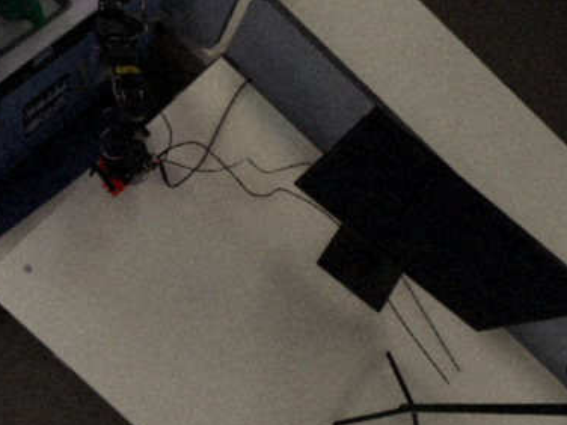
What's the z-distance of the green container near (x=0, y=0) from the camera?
3.4 feet

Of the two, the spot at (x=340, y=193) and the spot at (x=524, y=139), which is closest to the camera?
the spot at (x=340, y=193)

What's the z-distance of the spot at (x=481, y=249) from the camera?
3.5 feet

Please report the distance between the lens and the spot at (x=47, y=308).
3.5 feet

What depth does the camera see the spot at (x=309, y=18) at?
6.5 feet

